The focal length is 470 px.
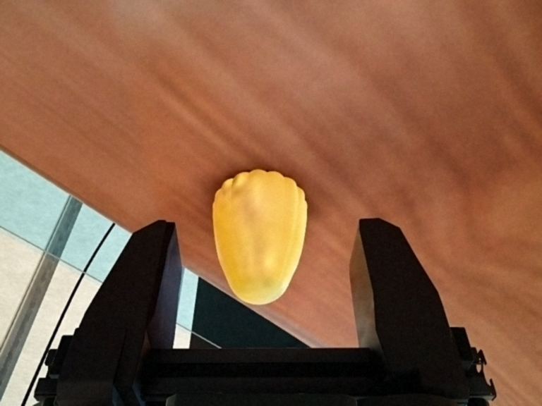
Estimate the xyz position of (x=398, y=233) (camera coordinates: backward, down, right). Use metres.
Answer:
(-0.126, 0.008, 0.034)

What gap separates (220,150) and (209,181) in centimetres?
1.3

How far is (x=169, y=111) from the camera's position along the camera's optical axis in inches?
5.22

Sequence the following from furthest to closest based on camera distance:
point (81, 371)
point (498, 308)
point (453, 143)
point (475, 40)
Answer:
point (498, 308) > point (453, 143) > point (475, 40) > point (81, 371)

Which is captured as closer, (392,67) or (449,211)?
(392,67)

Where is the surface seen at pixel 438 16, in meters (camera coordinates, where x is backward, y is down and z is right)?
(-0.115, -0.046, 0.041)

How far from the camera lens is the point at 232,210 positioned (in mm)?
138

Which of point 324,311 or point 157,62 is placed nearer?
point 157,62

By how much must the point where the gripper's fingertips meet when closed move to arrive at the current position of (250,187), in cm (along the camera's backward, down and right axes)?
(-0.2, -1.6, -0.5)

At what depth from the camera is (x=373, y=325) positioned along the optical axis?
0.106m

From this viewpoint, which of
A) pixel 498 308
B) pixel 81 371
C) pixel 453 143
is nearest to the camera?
pixel 81 371

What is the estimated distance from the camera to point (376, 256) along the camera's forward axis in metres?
0.120

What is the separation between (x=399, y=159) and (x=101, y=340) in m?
0.098

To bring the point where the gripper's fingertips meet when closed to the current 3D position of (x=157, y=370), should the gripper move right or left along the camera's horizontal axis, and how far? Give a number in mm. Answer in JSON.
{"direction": "left", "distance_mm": 25}

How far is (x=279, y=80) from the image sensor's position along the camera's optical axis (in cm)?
12.6

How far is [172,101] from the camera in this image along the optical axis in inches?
5.14

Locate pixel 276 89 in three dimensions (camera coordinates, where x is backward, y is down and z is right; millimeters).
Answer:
(-128, -31, 1)

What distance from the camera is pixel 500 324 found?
0.209 meters

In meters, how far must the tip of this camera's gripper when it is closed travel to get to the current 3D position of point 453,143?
0.063

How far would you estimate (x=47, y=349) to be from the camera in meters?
0.612

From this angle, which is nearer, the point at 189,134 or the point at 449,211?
the point at 189,134

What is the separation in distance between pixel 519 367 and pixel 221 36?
0.719 ft

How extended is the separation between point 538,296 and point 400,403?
13.8 centimetres

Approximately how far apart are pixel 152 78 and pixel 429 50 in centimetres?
7.3

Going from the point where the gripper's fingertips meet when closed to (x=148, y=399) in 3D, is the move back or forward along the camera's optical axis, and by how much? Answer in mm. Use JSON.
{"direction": "back", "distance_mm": 37}

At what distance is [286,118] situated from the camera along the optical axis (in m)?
0.135

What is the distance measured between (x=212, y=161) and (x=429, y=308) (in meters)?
0.076
